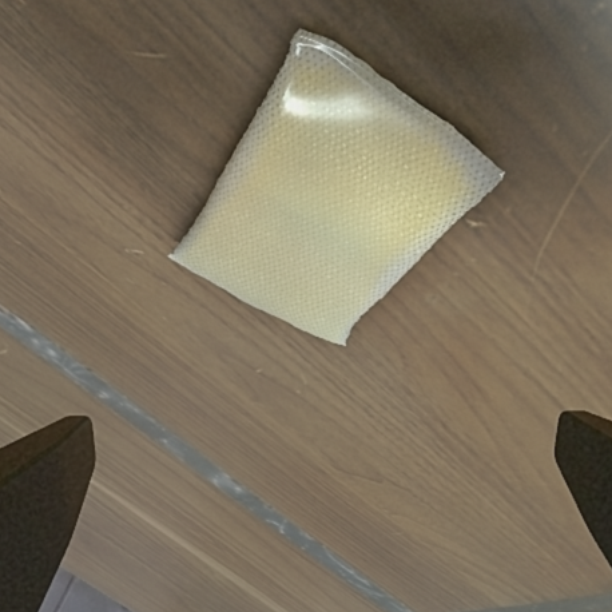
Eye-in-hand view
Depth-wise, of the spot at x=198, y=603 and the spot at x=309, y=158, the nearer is the spot at x=309, y=158.
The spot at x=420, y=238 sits 18.8 centimetres from the camera.
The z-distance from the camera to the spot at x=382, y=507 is 32.5 centimetres.
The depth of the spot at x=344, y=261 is 20.6 centimetres.
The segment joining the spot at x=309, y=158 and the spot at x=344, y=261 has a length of 4.2 centimetres.
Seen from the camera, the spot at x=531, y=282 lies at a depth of 20.8 centimetres.
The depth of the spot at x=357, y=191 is 18.7 centimetres.
